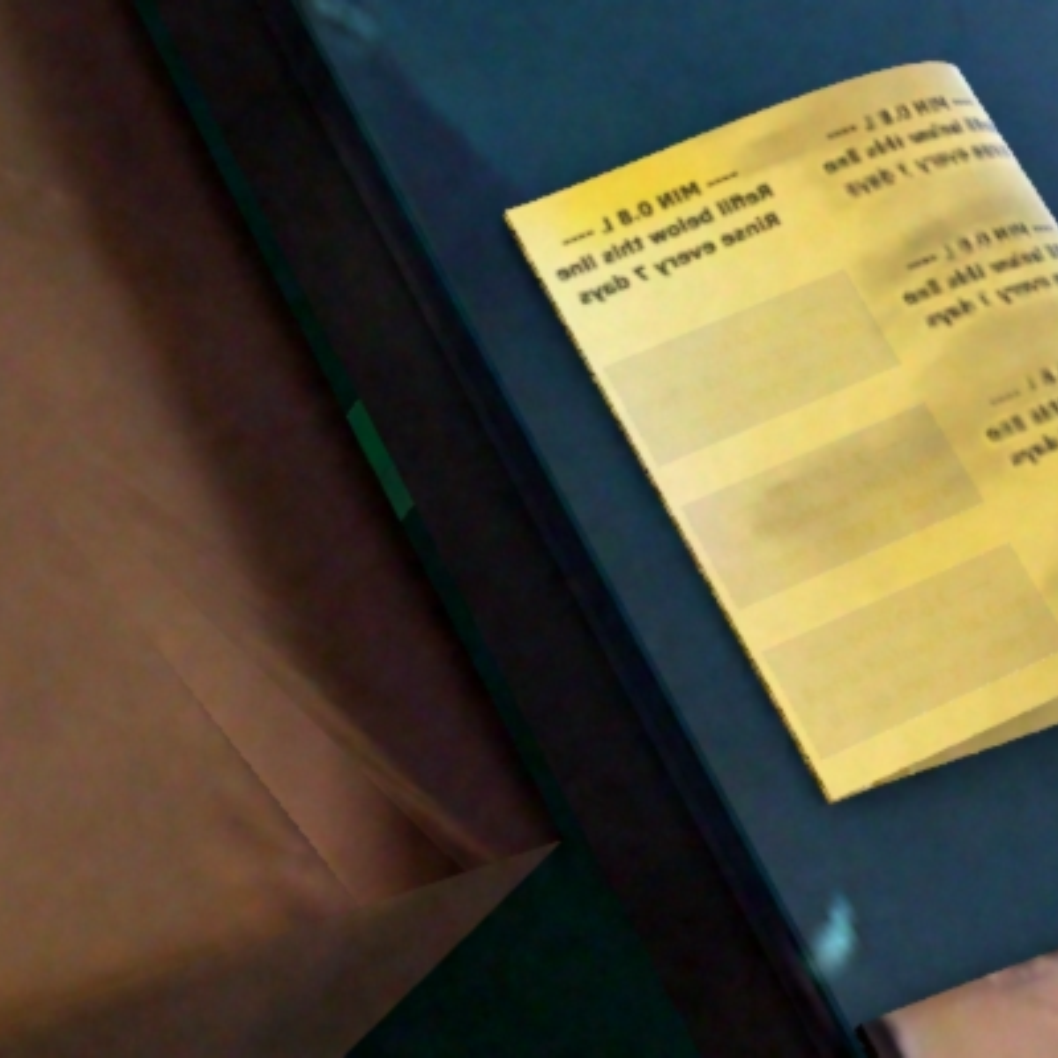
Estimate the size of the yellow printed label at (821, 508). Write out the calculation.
True span ~ 6.0 cm
Opposite edges: (709, 558), (954, 450)
Apparent span = sqrt((954 - 709)**2 + (558 - 450)**2) = 268 px
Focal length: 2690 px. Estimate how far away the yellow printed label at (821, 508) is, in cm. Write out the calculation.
Distance from the camera = focal length * true span / apparent span = 2690 * 6.0 / 268 = 60.2 cm
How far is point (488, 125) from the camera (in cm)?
61.3
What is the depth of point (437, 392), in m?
0.58
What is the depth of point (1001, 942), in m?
0.55
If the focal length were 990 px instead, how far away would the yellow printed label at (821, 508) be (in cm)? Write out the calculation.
Distance from the camera = focal length * true span / apparent span = 990 * 6.0 / 268 = 22.2 cm
